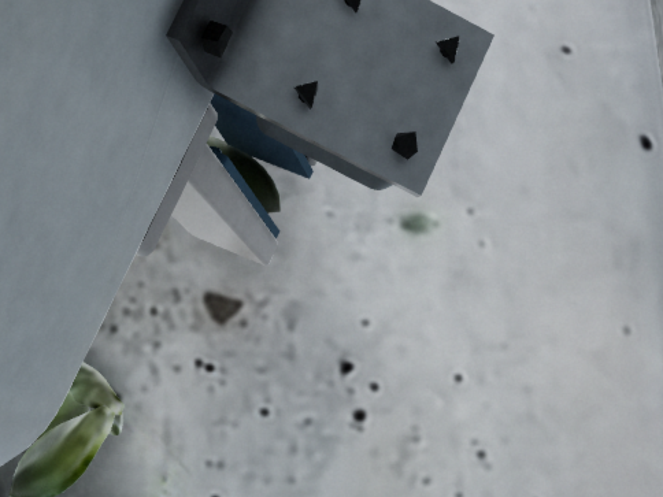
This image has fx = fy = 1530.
1. Could you check which is nearer to the camera, point (x=86, y=292) or point (x=159, y=333)? Use a full sentence.
Of point (x=86, y=292) and point (x=159, y=333), nearest the camera position is point (x=86, y=292).
2. Estimate depth: point (x=400, y=459). Roughly is fine. Use a full sentence.
The distance from the camera to point (x=400, y=459) comes out to 0.35 metres.
3. Tell me how far into the scene point (x=80, y=455) sits, measured from the camera. Roughly is fine. Use a full sentence.
In camera coordinates, point (x=80, y=455) has a depth of 0.32 metres.
